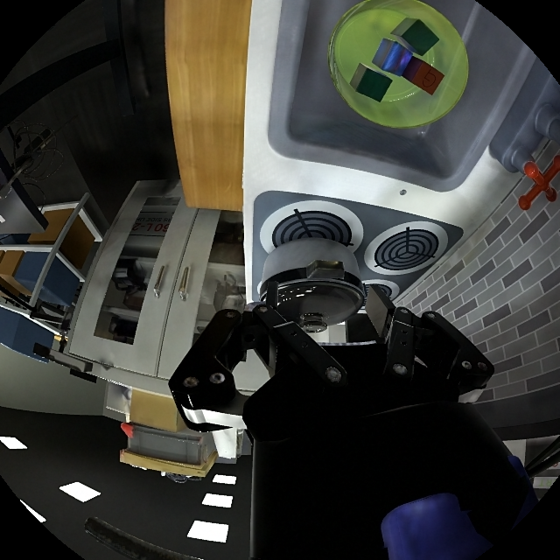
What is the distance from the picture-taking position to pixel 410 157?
17.1cm

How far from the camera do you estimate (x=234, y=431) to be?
2.165 feet

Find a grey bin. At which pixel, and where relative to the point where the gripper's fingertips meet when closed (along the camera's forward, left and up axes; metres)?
(154, 446), offset (0.401, 0.458, -0.557)

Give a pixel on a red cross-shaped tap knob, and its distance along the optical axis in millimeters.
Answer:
(524, 203), 102 millimeters

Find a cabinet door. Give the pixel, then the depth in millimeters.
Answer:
(145,230), 961 millimeters

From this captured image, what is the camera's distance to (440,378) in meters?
0.073

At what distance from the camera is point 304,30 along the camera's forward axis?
0.263ft

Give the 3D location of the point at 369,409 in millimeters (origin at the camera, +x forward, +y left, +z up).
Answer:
(66, -30, -43)

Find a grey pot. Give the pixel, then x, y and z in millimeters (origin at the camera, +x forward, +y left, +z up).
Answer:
(299, 258), at (236, -20, 22)

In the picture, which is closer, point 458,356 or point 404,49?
point 458,356

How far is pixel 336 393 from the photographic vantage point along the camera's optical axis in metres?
0.068

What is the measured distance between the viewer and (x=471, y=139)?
0.421 feet

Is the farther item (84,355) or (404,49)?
(84,355)

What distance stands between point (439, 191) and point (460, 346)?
163 millimetres

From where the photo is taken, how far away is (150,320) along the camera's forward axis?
0.771 m

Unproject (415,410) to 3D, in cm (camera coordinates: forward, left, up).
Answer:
(3.6, -2.7, -2.6)

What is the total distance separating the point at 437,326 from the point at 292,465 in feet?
0.358

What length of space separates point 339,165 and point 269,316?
0.444ft

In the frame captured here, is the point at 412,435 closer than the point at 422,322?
Yes

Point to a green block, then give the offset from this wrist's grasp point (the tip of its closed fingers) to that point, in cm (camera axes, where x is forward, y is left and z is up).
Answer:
(372,81), offset (-4.1, -4.4, 17.2)

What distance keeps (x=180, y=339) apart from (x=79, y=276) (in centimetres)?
115.5

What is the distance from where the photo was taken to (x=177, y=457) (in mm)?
574
